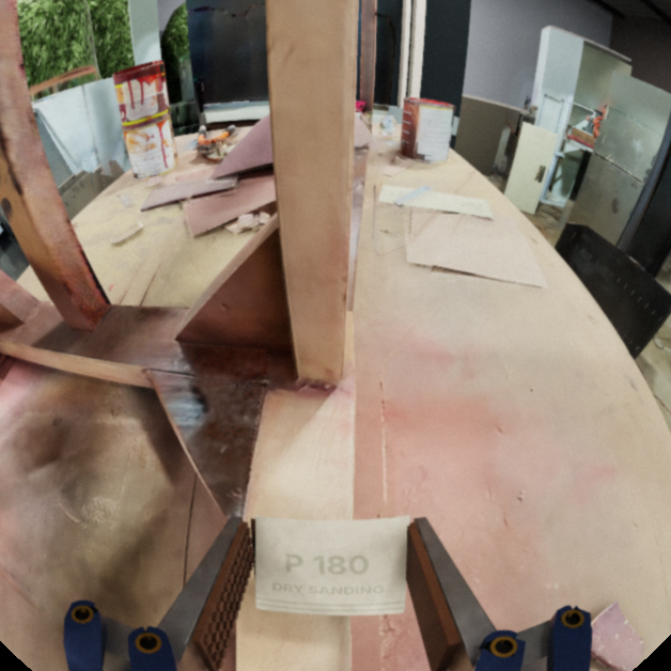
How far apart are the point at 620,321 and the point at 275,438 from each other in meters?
1.933

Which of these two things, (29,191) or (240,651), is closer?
(240,651)

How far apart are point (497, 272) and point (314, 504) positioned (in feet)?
1.007

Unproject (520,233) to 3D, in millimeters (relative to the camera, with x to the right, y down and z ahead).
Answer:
(270, -144, 395)

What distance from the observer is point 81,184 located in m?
0.947

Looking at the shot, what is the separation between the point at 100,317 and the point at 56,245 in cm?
7.9

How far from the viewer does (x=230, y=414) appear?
0.577ft

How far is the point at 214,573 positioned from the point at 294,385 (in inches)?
5.00

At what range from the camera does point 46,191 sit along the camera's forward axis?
14.0cm

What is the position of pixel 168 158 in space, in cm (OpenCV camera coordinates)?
(-37.3, -38.7, 56.8)

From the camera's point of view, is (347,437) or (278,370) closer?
(347,437)

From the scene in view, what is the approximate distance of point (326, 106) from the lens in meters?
0.081

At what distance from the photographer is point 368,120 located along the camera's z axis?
618mm

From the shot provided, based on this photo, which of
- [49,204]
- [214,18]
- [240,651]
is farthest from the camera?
[214,18]

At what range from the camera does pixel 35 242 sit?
145 mm

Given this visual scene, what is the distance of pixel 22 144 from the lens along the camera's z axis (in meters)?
0.106

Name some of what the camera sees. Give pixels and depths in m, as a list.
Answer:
- paint can [139, 107]: 0.448 m
- flat beige sandpaper sheet [504, 253]: 0.355 m
- curved mauve sandpaper sheet [249, 152]: 0.472 m

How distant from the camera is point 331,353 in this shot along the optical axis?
17.2 cm
